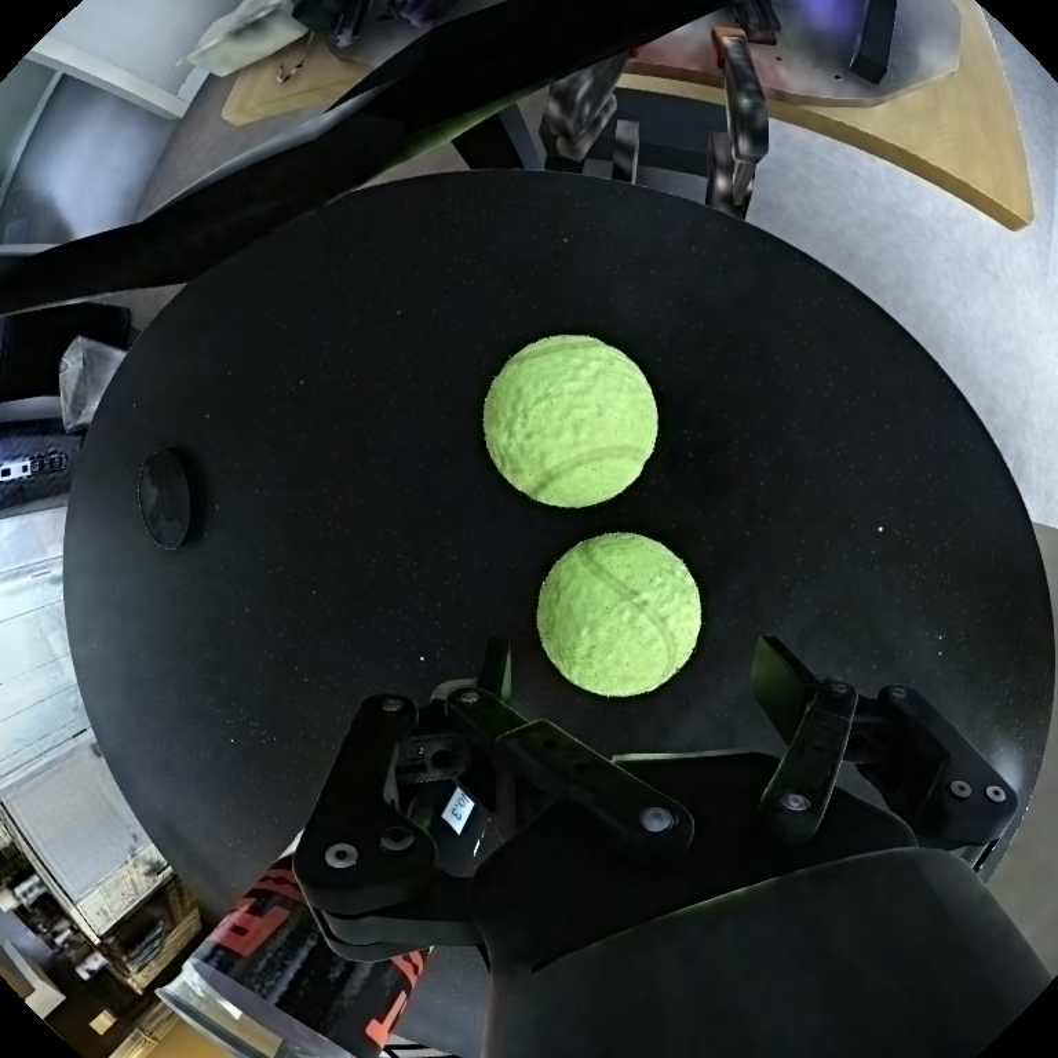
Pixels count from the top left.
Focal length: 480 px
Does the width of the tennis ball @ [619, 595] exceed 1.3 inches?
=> yep
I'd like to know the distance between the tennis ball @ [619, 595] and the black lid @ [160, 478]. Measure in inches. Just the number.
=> 13.1
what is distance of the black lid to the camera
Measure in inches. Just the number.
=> 11.0
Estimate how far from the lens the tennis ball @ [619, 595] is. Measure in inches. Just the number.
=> 6.5
